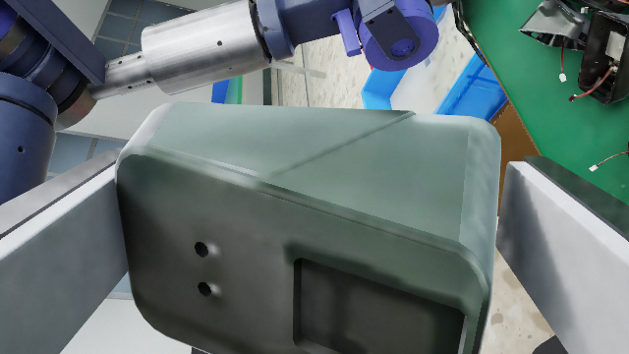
Relative to the camera, the housing at (607,51) sits at a depth of 36.8 cm.
To point right at the housing at (607,51), I need to shift 21.8 cm to the right and 0.7 cm up.
